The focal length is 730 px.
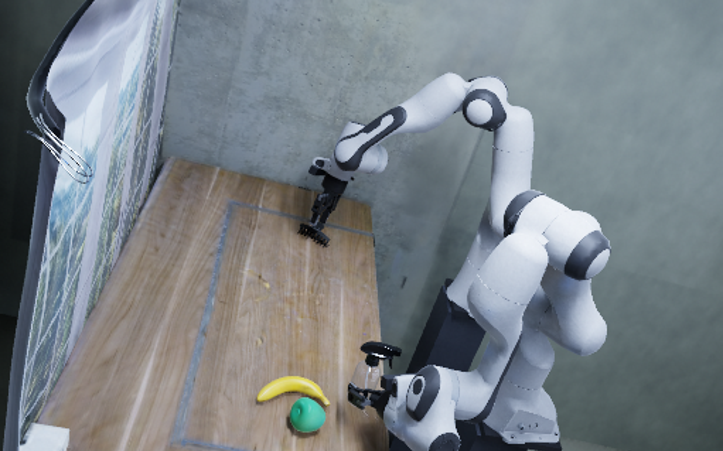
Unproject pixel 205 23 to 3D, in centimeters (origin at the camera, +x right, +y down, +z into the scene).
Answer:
(-50.0, -65.1, 234.1)

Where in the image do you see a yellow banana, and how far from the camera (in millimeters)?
[266, 395], 1645 millimeters

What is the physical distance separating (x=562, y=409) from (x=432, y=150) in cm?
134.7

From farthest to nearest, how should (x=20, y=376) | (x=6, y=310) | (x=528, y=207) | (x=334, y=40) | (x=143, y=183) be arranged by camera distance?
(x=6, y=310), (x=334, y=40), (x=143, y=183), (x=528, y=207), (x=20, y=376)

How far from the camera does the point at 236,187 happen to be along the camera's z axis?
2.48 m

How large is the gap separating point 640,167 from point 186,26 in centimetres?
163.7

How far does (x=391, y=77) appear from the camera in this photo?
243.0cm

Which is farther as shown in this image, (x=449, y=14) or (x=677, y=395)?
(x=677, y=395)

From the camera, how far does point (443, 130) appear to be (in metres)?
2.52

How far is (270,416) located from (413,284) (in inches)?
50.27

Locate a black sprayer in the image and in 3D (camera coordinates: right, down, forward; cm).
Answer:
(381, 352), at (4.5, 29.1, 166.3)

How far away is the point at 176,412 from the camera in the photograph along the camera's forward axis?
5.110 feet

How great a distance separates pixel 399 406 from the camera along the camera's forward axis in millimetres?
1511

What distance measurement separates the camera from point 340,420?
1675mm

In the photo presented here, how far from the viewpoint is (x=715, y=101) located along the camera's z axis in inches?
97.60

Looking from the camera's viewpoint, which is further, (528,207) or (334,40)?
(334,40)

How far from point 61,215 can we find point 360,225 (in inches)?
56.64

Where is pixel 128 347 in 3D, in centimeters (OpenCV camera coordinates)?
(-54.0, 28.1, 168.3)

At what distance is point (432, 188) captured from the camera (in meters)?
2.63
